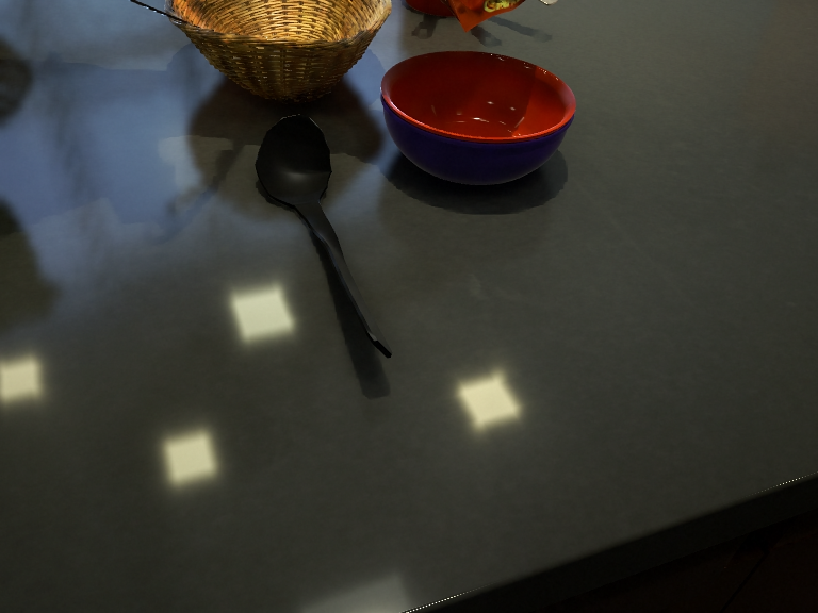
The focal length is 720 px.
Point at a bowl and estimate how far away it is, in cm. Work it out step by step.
Location: (510, 156)
Edges: (388, 131), (554, 152)
Apparent span = sqrt((554 - 388)^2 + (152 - 131)^2) = 167 px
Actual span: about 11.3 cm
Depth = focal length * actual span / apparent span = 720 * 11.3 / 167 = 48.7 cm
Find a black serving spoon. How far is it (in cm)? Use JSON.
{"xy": [293, 180], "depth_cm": 48.9}
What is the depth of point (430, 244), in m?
0.453
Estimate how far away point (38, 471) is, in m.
0.314
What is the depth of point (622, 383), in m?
0.375
